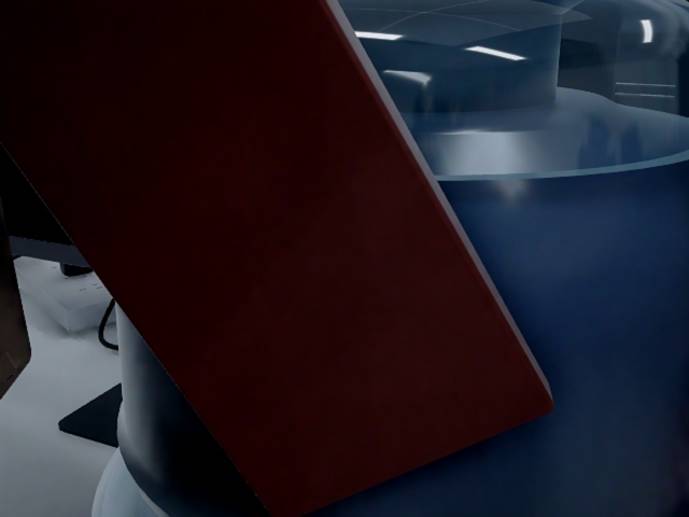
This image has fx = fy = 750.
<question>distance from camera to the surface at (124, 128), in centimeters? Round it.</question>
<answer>5 cm</answer>
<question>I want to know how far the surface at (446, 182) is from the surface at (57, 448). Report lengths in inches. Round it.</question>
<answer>23 in</answer>
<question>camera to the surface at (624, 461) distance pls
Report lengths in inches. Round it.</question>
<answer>3 in</answer>
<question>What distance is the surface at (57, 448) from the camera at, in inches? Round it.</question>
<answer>22 in</answer>
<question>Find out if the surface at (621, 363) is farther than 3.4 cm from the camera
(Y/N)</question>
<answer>Y</answer>
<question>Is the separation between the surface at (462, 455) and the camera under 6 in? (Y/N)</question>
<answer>Y</answer>
